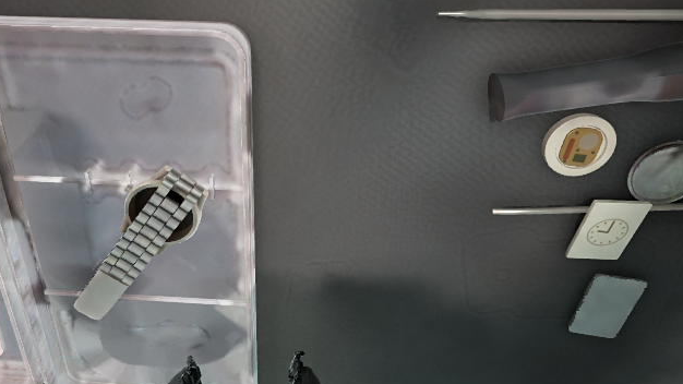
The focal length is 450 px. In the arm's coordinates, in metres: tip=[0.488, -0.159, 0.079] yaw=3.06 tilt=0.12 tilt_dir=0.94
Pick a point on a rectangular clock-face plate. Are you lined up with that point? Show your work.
Rectangular clock-face plate: pixel (599, 231)
Spot straight below the gripper: (271, 226)
Error right in the image ≈ 0.117 m
Error up in the image ≈ 0.007 m
Image right, in the arm's axes = (cos(yaw), sin(yaw)) = (cos(3.06), sin(3.06)) = (-0.997, 0.082)
Image up, in the arm's axes = (-sin(yaw), cos(yaw)) = (-0.082, -0.997)
Move = error right × image right + error up × image up = 0.117 × (-0.997, 0.082) + 0.007 × (-0.082, -0.997) = (-0.117, 0.003) m
Goal = tip + move = (0.488, -0.159) + (-0.117, 0.003) = (0.371, -0.156) m
Length of the move = √((-0.117)² + 0.003²) = 0.117 m
Lined up (within 0.02 m)? 0.117 ≥ 0.02, so no
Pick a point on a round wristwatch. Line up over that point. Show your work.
Round wristwatch: pixel (150, 232)
Spot straight below the gripper: (271, 226)
Error right in the image ≈ -0.043 m
Error up in the image ≈ 0.005 m
Image right, in the arm's axes = (cos(yaw), sin(yaw)) = (cos(3.06), sin(3.06)) = (-0.997, 0.082)
Image up, in the arm's axes = (-sin(yaw), cos(yaw)) = (-0.082, -0.997)
Move = error right × image right + error up × image up = -0.043 × (-0.997, 0.082) + 0.005 × (-0.082, -0.997) = (0.042, -0.009) m
Goal = tip + move = (0.488, -0.159) + (0.042, -0.009) = (0.530, -0.168) m
Length of the move = √(0.042² + (-0.009)²) = 0.043 m
Lined up already (within 0.02 m)? 0.043 ≥ 0.02, so no
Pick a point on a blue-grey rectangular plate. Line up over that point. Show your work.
Blue-grey rectangular plate: pixel (616, 298)
Spot straight below the gripper: (271, 226)
Error right in the image ≈ 0.134 m
Error up in the image ≈ -0.026 m
Image right, in the arm's axes = (cos(yaw), sin(yaw)) = (cos(3.06), sin(3.06)) = (-0.997, 0.082)
Image up, in the arm's axes = (-sin(yaw), cos(yaw)) = (-0.082, -0.997)
Move = error right × image right + error up × image up = 0.134 × (-0.997, 0.082) + (-0.026) × (-0.082, -0.997) = (-0.131, 0.037) m
Goal = tip + move = (0.488, -0.159) + (-0.131, 0.037) = (0.357, -0.122) m
Length of the move = √((-0.131)² + 0.037²) = 0.136 m
Lined up already (within 0.02 m)? 0.136 ≥ 0.02, so no
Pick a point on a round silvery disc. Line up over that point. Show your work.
Round silvery disc: pixel (669, 162)
Spot straight below the gripper: (271, 226)
Error right in the image ≈ 0.134 m
Error up in the image ≈ 0.033 m
Image right, in the arm's axes = (cos(yaw), sin(yaw)) = (cos(3.06), sin(3.06)) = (-0.997, 0.082)
Image up, in the arm's axes = (-sin(yaw), cos(yaw)) = (-0.082, -0.997)
Move = error right × image right + error up × image up = 0.134 × (-0.997, 0.082) + 0.033 × (-0.082, -0.997) = (-0.136, -0.022) m
Goal = tip + move = (0.488, -0.159) + (-0.136, -0.022) = (0.352, -0.181) m
Length of the move = √((-0.136)² + (-0.022)²) = 0.138 m
Lined up already (within 0.02 m)? 0.138 ≥ 0.02, so no
